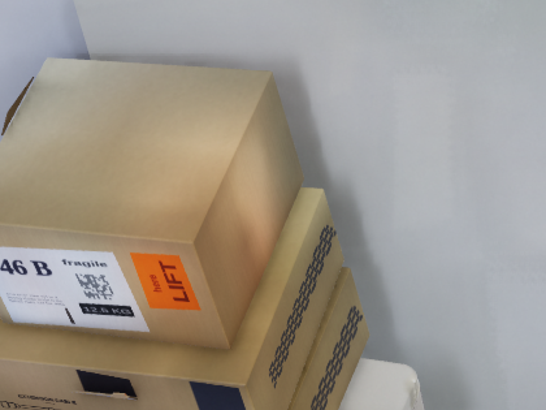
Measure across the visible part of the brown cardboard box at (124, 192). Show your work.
True size ≈ 28.2 cm
Edge pixels: (107, 335), (140, 62)
Size in the image = √((140 − 107)² + (335 − 62)²) = 275 px
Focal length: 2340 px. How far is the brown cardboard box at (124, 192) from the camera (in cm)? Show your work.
Depth = focal length × true size / size in the image = 2340 × 28.2 / 275 = 240.0 cm
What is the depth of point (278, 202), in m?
2.377
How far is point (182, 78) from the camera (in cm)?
236.7
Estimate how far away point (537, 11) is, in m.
2.302
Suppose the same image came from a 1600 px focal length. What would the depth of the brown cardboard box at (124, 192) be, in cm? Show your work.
Depth = focal length × true size / size in the image = 1600 × 28.2 / 275 = 164.1 cm
